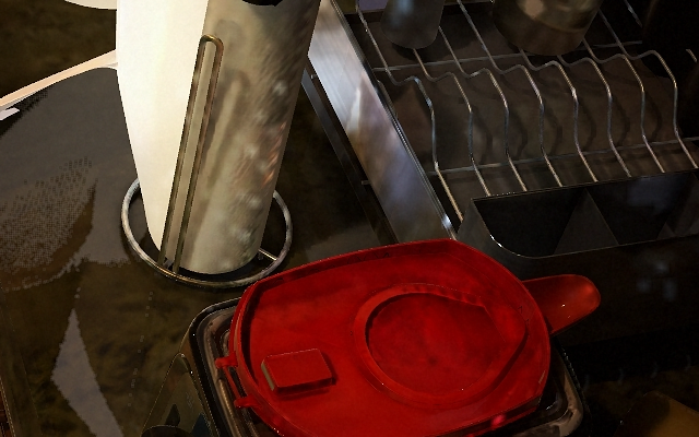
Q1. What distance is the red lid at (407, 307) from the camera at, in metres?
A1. Roughly 0.980 meters from the viewpoint.

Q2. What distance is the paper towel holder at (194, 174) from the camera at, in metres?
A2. Roughly 1.111 meters from the viewpoint.

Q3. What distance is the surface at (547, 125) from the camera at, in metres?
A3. Roughly 1.353 meters from the viewpoint.

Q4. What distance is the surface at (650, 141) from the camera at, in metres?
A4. Roughly 1.366 meters from the viewpoint.

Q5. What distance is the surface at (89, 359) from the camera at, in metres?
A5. Roughly 1.137 meters from the viewpoint.

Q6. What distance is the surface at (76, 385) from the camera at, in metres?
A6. Roughly 1.121 meters from the viewpoint.

